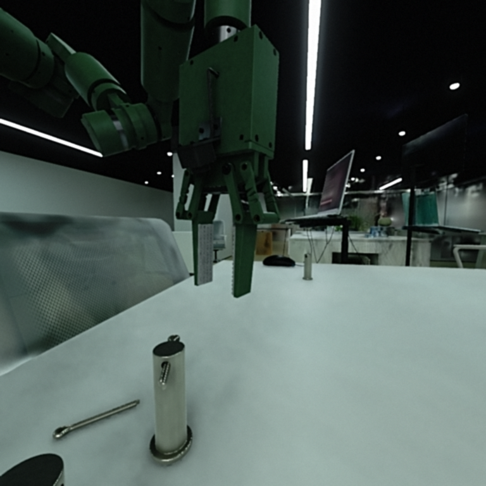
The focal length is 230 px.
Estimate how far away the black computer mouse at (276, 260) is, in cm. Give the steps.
Actual span: about 10.4 cm
Opposite edges: (263, 260), (294, 261)
Span in pixels = sqrt((294 - 263)^2 + (261 - 260)^2) = 31 px
Depth = focal length * actual span / span in pixels = 230 * 10.4 / 31 = 77.2 cm
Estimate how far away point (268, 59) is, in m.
0.20
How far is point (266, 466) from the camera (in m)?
0.14
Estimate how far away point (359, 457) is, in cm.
14.1
